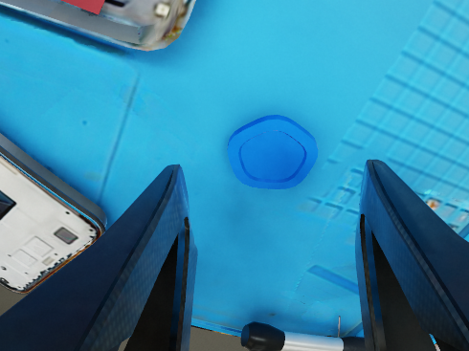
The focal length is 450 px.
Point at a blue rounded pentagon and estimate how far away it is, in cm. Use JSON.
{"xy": [265, 148], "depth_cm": 12.9}
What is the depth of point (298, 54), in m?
0.116
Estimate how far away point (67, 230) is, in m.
0.143
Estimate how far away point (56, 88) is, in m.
0.121
